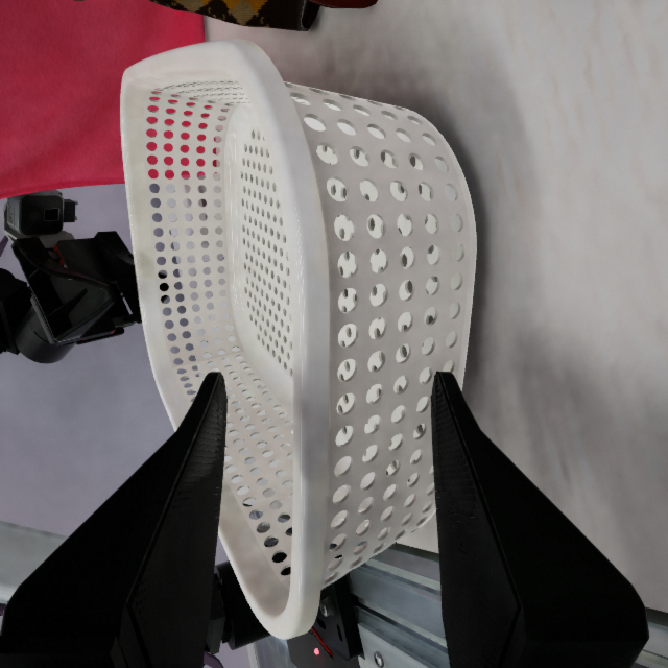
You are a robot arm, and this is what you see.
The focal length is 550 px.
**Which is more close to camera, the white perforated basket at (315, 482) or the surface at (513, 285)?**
the white perforated basket at (315, 482)

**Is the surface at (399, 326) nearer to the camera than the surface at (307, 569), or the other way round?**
the surface at (307, 569)

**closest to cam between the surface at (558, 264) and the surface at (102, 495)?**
the surface at (558, 264)

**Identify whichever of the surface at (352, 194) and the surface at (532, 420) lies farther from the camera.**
the surface at (532, 420)

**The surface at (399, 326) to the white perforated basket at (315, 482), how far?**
111 millimeters

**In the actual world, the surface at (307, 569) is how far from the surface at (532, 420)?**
95 millimeters

